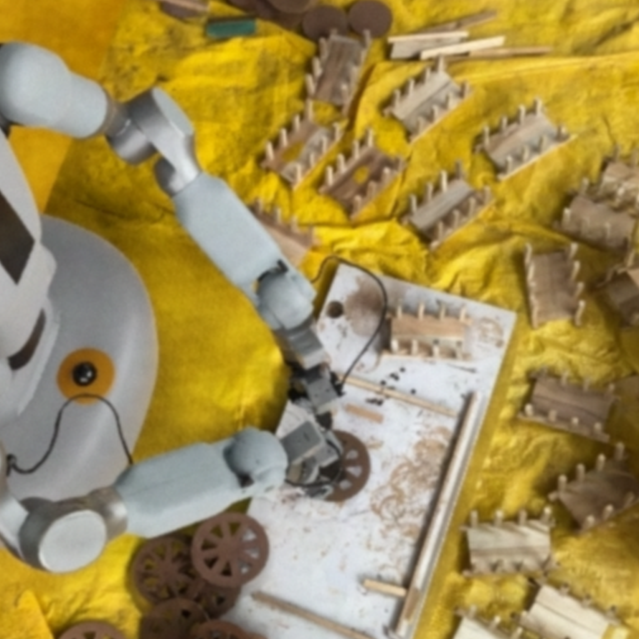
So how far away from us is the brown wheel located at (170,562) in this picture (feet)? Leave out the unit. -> 8
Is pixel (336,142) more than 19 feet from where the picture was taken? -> No.
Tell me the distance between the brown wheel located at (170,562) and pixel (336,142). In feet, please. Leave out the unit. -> 3
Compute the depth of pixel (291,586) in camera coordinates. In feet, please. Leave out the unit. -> 8
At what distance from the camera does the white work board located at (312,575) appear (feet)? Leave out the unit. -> 8
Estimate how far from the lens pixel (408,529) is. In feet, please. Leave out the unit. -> 8
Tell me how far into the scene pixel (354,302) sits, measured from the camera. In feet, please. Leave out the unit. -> 8
